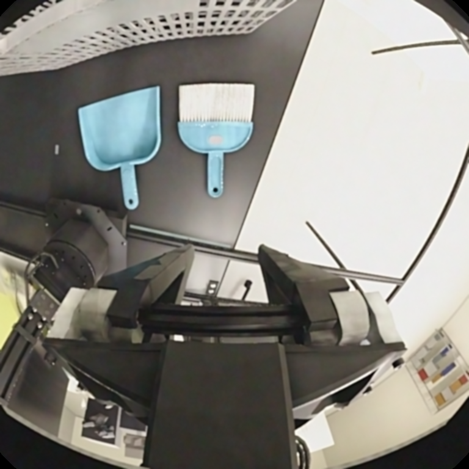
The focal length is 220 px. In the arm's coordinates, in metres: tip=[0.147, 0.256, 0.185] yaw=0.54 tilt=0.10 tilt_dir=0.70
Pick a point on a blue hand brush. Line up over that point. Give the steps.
Blue hand brush: pixel (193, 135)
Where the gripper would land: (214, 166)
Error right in the image ≈ -0.036 m
Error up in the image ≈ 0.057 m
Image right, in the arm's axes = (cos(yaw), sin(yaw)) = (cos(0.54), sin(0.54)) = (0.858, 0.514)
Image up, in the arm's axes = (-sin(yaw), cos(yaw)) = (-0.514, 0.858)
Move = error right × image right + error up × image up = -0.036 × (0.858, 0.514) + 0.057 × (-0.514, 0.858) = (-0.060, 0.030) m
Goal = tip + move = (0.147, 0.256) + (-0.060, 0.030) = (0.087, 0.286) m
Distance to move = √((-0.060)² + 0.030²) = 0.067 m
Lined up to begin with (within 0.02 m)? 0.067 ≥ 0.02, so no
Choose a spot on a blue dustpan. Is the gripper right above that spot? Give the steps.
Blue dustpan: pixel (127, 117)
Where the gripper would land: (214, 166)
Error right in the image ≈ -0.151 m
Error up in the image ≈ 0.101 m
Image right, in the arm's axes = (cos(yaw), sin(yaw)) = (cos(0.54), sin(0.54)) = (0.858, 0.514)
Image up, in the arm's axes = (-sin(yaw), cos(yaw)) = (-0.514, 0.858)
Move = error right × image right + error up × image up = -0.151 × (0.858, 0.514) + 0.101 × (-0.514, 0.858) = (-0.181, 0.009) m
Goal = tip + move = (0.147, 0.256) + (-0.181, 0.009) = (-0.034, 0.265) m
Distance to move = √((-0.181)² + 0.009²) = 0.181 m
Lined up (within 0.02 m)? 0.181 ≥ 0.02, so no
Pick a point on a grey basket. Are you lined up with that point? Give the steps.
Grey basket: pixel (125, 11)
Where the gripper would land: (214, 166)
Error right in the image ≈ -0.094 m
Error up in the image ≈ 0.215 m
Image right, in the arm's axes = (cos(yaw), sin(yaw)) = (cos(0.54), sin(0.54)) = (0.858, 0.514)
Image up, in the arm's axes = (-sin(yaw), cos(yaw)) = (-0.514, 0.858)
Move = error right × image right + error up × image up = -0.094 × (0.858, 0.514) + 0.215 × (-0.514, 0.858) = (-0.191, 0.136) m
Goal = tip + move = (0.147, 0.256) + (-0.191, 0.136) = (-0.044, 0.392) m
Distance to move = √((-0.191)² + 0.136²) = 0.234 m
Lined up (within 0.02 m)? 0.234 ≥ 0.02, so no
